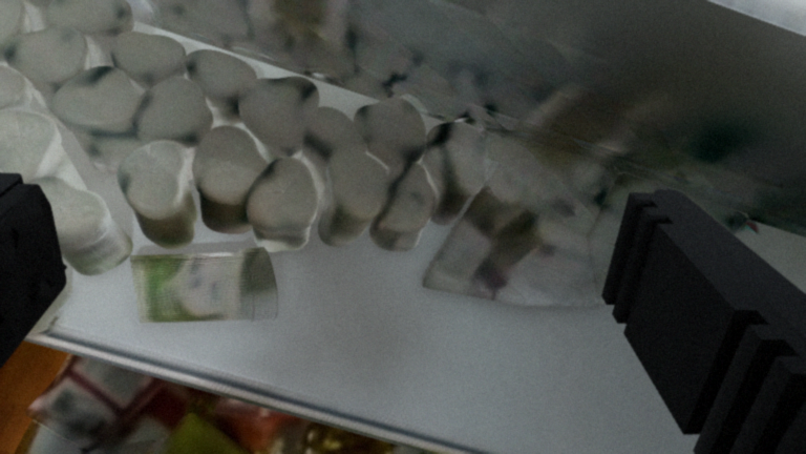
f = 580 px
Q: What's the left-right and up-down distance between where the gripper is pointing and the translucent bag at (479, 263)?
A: Right: 8.6 cm and down: 21.6 cm
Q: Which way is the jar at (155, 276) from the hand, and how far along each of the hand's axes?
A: Left: 14.3 cm, down: 17.8 cm and forward: 25.9 cm
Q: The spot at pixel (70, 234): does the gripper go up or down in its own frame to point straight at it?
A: Down
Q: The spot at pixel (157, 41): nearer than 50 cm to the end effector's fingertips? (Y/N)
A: Y
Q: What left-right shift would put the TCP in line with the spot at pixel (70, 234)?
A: Left: 18.1 cm
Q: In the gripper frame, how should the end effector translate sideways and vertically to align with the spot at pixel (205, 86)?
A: Left: 11.9 cm and down: 8.0 cm
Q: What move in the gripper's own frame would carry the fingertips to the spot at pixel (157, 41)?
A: Left: 15.7 cm, down: 5.4 cm and forward: 39.2 cm
